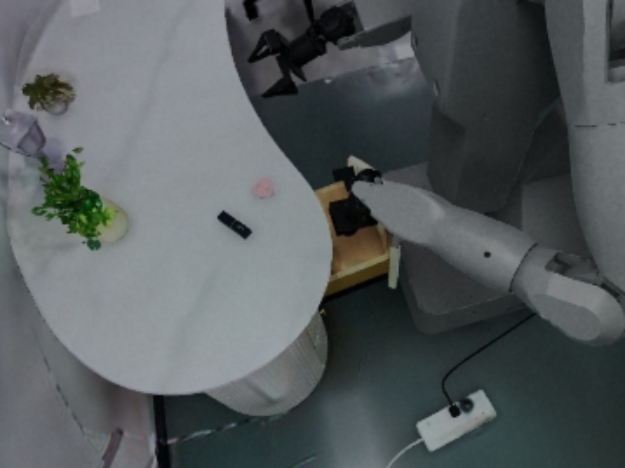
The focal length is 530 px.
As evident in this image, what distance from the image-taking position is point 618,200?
0.643 metres

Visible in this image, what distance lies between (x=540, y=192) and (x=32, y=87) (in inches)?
48.63

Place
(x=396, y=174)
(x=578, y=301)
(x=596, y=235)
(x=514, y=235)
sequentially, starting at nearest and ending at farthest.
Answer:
(x=596, y=235) → (x=578, y=301) → (x=514, y=235) → (x=396, y=174)

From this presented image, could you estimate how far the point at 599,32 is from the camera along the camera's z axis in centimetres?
57.7

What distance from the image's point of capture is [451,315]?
149.2 cm

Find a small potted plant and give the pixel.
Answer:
(44,94)

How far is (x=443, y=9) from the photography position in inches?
31.09

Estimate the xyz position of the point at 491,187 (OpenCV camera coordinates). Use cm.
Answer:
(42.1, -11.0, 121.5)

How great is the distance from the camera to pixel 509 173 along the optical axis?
1.177 metres

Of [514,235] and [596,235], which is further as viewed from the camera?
[514,235]

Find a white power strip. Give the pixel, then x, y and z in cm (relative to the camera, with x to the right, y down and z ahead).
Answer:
[437,434], at (36.9, 58.7, 151.5)

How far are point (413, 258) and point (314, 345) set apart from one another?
1.287 feet

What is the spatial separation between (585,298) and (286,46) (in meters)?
0.771

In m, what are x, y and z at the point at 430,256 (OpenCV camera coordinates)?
(0.351, 0.067, 1.537)

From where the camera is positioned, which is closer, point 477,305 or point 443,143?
point 443,143

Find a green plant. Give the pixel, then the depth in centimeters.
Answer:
(101,228), 105.0 centimeters

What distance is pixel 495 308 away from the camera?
153.9 centimetres

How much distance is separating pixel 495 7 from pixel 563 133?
0.557 metres

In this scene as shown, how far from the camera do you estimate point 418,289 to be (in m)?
1.495

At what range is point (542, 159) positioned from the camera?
1.271m
